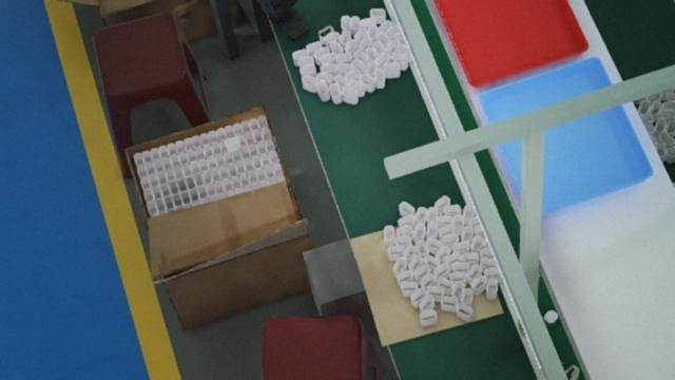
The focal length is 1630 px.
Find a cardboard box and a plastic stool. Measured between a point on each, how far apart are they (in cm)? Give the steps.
Cardboard box: pixel (195, 257), depth ≈ 508.1 cm
Plastic stool: pixel (131, 50), depth ≈ 537.8 cm
Gap across the image ≈ 71.1 cm
Depth gap = 537.8 - 508.1 = 29.7 cm
Total distance = √(gap across the image² + depth gap²) = √(71.1² + 29.7²) = 77.1 cm
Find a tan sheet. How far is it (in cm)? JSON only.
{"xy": [394, 316], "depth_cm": 452.4}
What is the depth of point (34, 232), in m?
5.61
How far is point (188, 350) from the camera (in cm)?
535.3
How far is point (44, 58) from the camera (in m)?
5.95
